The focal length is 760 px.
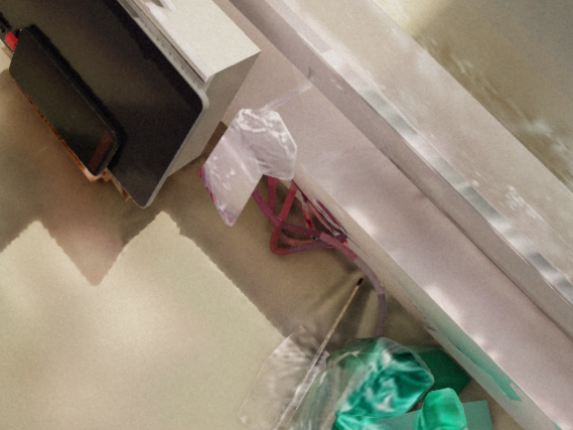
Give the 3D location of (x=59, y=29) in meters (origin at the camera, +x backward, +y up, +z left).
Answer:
(-0.768, 0.188, 0.230)

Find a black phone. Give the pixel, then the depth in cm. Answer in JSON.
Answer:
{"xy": [54, 89], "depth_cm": 80.6}

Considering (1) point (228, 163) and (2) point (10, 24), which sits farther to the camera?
(2) point (10, 24)

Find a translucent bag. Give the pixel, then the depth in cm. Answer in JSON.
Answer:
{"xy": [252, 131], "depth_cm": 71.4}

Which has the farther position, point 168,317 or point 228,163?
point 168,317

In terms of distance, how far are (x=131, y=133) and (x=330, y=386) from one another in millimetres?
333

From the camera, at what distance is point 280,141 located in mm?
698

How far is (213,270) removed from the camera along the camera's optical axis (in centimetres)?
87.0

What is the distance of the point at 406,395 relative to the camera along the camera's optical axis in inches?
29.94

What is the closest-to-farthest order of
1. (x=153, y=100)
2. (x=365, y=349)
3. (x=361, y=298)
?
(x=153, y=100) → (x=365, y=349) → (x=361, y=298)

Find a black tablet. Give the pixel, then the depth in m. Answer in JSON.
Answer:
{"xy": [127, 54], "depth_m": 0.715}

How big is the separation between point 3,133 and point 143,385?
0.336 meters

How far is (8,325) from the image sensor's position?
2.776ft

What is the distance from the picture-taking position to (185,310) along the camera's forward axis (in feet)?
2.820

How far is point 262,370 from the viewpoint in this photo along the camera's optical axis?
2.783ft

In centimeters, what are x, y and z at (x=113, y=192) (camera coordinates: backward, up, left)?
(-88.0, 2.6, 20.1)

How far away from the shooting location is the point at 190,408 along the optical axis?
2.756 feet

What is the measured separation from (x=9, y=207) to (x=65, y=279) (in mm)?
107

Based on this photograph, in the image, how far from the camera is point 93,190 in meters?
0.879

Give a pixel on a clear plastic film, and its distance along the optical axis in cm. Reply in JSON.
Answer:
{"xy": [277, 379], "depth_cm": 84.8}

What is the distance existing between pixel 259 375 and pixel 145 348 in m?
0.131
